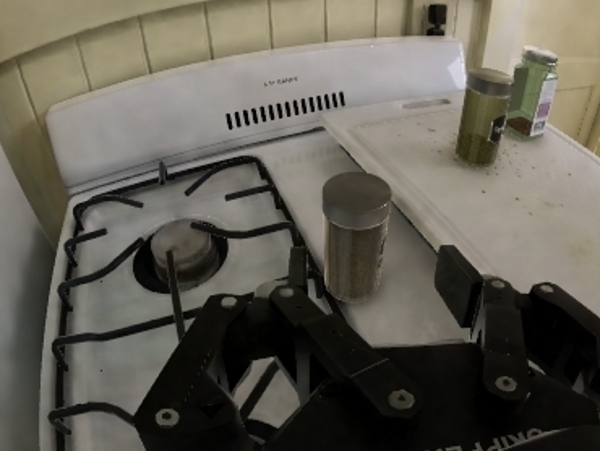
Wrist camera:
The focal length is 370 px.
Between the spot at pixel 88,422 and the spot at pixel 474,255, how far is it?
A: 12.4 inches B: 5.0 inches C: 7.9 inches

A

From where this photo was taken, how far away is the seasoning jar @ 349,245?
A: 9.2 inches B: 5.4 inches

A

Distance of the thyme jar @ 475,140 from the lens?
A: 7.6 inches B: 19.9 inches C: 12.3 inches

C

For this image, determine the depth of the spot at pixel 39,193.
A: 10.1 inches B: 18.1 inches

B

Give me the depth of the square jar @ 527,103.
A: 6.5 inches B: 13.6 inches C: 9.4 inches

B

